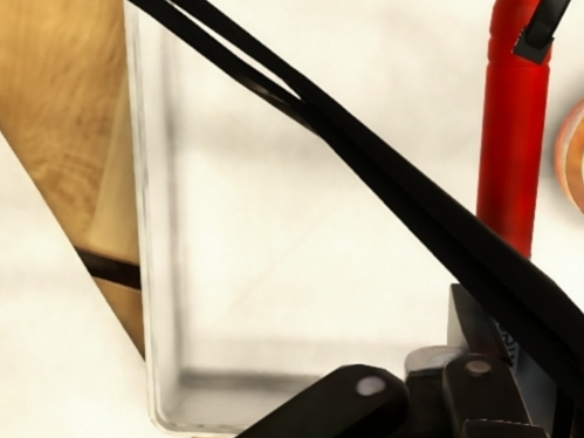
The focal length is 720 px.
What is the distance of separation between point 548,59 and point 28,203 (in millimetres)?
170

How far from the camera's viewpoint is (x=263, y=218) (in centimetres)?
23.3

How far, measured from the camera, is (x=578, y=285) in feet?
0.759

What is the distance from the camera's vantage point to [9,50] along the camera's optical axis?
22.6cm

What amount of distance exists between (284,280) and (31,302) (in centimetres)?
8.6

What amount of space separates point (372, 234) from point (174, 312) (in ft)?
0.231

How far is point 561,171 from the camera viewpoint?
21.2 centimetres

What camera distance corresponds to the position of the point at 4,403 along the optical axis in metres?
0.263

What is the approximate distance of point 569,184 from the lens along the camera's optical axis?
0.680 ft

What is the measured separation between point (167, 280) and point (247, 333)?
0.111 ft

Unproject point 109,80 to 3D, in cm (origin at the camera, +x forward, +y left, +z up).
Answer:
(22.7, 5.6, 4.3)

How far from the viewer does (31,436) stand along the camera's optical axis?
26.6 cm

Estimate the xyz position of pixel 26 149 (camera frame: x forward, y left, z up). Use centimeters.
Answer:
(23.6, 8.4, 2.2)

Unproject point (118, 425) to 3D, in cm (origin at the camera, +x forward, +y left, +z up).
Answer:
(26.2, 6.1, -7.3)

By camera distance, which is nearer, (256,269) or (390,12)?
(390,12)

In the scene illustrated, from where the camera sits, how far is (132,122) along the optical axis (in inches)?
7.89

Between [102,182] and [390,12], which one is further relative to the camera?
[102,182]

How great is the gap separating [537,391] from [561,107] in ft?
0.351

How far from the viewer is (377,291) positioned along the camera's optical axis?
0.780 feet

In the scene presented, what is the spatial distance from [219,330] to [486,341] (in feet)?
0.426
